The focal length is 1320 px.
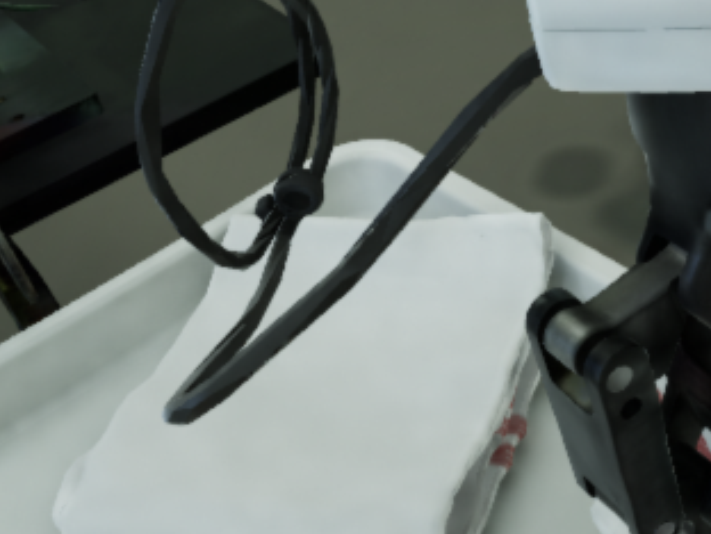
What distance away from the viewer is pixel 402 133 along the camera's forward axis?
2.040 m

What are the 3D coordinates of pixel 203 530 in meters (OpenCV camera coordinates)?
(-0.050, 0.087, 0.445)

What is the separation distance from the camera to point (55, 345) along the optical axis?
1.813 feet

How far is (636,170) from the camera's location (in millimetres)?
1830

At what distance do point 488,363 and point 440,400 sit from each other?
22mm

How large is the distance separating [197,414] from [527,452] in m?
0.234

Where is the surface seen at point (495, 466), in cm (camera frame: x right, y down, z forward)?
(4.9, 7.0, 46.1)

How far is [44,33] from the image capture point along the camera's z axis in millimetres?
795

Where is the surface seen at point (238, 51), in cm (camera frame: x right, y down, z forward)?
(-6.0, -11.3, 72.7)

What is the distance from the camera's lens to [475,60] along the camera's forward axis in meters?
2.159

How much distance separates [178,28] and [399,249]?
0.291 m

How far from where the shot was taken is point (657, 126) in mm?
240

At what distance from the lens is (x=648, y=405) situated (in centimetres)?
24.9

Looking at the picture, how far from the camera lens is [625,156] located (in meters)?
1.862

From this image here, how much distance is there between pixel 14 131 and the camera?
69.0cm
